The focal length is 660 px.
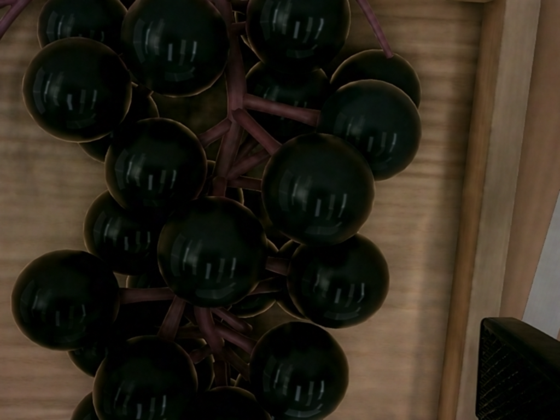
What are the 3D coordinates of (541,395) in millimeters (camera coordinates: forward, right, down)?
(95, 38, 27)

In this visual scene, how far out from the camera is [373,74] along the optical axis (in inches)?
5.55

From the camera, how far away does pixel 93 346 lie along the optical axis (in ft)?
0.465

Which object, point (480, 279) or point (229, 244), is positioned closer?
point (229, 244)

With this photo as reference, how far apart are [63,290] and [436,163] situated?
95 millimetres

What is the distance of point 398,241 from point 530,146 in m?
0.045

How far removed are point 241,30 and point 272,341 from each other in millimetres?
64

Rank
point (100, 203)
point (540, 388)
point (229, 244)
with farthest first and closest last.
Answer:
1. point (100, 203)
2. point (229, 244)
3. point (540, 388)

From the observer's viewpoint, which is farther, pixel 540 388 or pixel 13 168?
pixel 13 168

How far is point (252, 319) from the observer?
6.96 inches

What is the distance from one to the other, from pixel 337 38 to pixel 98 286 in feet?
0.218

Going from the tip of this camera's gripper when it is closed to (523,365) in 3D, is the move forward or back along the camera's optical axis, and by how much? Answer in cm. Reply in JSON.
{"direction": "back", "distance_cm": 2.1}

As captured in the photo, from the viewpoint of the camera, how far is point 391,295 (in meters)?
0.176

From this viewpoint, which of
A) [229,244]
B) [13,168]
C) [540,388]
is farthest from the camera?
[13,168]

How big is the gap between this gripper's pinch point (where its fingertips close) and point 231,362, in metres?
0.032

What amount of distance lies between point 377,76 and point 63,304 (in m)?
0.079

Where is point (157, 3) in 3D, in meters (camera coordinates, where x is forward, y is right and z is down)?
(0.120, -0.022, -0.038)

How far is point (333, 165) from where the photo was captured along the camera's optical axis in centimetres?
11.2

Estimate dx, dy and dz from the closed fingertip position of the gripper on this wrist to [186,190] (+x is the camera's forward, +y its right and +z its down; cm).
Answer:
(0.9, -0.6, -3.1)

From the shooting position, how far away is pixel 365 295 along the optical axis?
0.129 meters

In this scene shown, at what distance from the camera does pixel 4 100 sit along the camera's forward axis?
16.2 centimetres

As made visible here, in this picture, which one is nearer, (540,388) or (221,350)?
(540,388)

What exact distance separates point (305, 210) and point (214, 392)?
0.051 metres

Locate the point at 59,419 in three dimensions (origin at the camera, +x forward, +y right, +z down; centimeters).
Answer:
(18.3, -6.1, 5.8)

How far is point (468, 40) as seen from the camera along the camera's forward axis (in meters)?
0.160

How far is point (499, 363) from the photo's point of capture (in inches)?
4.29

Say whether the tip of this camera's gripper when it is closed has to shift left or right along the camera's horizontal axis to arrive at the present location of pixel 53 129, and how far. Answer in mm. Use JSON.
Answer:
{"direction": "left", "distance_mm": 31}
